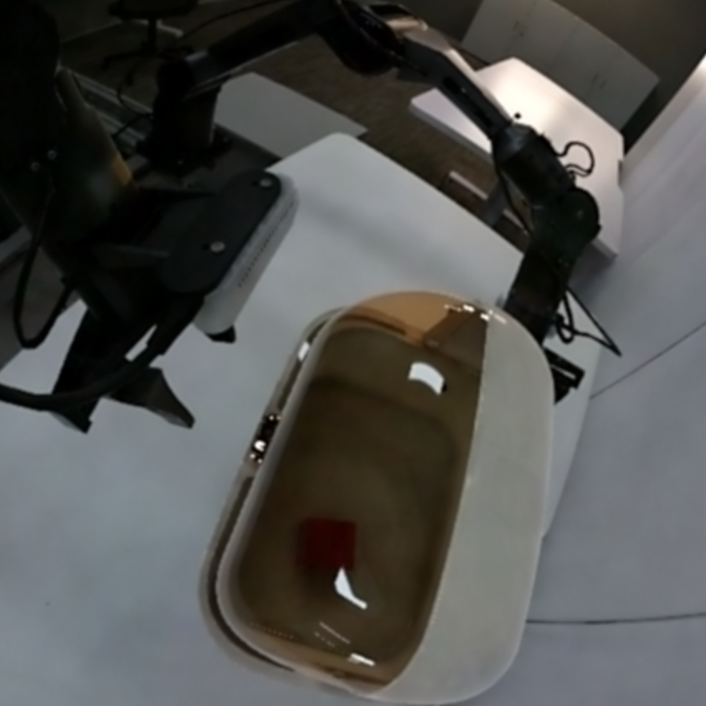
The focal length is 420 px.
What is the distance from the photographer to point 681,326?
1.663 ft

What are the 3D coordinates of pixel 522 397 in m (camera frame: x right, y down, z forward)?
(0.116, 0.030, 0.273)

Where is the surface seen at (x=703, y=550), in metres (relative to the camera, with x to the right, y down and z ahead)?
(0.318, 0.170, 0.259)

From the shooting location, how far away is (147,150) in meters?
0.538

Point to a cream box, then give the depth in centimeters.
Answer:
[411, 441], 24.2 centimeters

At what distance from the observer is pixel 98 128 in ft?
0.465

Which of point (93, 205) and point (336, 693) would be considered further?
point (336, 693)

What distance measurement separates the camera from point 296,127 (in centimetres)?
126.9

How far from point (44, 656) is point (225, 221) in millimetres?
460

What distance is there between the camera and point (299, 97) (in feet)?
4.547

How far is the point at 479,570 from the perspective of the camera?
0.666ft

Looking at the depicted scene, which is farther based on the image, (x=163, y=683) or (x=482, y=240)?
(x=482, y=240)

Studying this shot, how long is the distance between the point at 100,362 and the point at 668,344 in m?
0.688

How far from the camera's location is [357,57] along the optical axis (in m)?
0.329

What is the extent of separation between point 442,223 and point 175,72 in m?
0.529

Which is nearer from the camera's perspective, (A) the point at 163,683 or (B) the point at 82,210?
(B) the point at 82,210

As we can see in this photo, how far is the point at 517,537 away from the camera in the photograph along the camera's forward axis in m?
0.225

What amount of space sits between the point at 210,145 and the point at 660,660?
818mm
